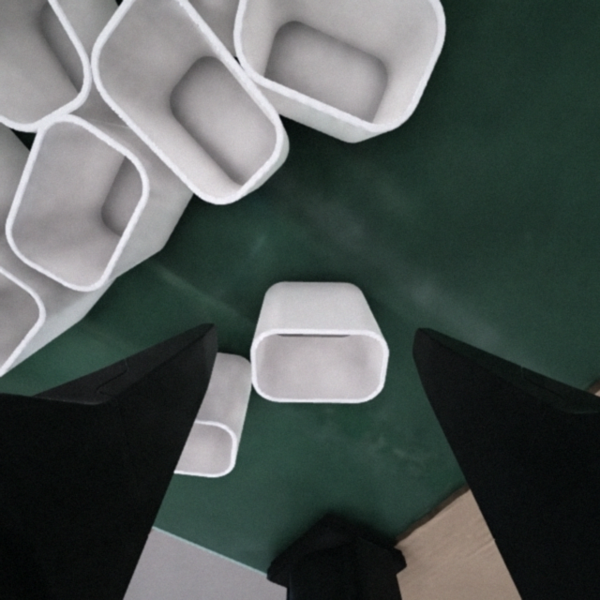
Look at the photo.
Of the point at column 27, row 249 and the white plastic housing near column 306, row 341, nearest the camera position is the point at column 27, row 249.
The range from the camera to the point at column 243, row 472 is eighteen centimetres.
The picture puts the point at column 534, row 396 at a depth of six centimetres.
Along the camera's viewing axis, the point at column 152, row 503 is seven centimetres out.
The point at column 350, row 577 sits seventeen centimetres from the camera.
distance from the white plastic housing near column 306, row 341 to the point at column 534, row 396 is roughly nine centimetres
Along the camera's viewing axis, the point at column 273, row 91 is seven centimetres out.
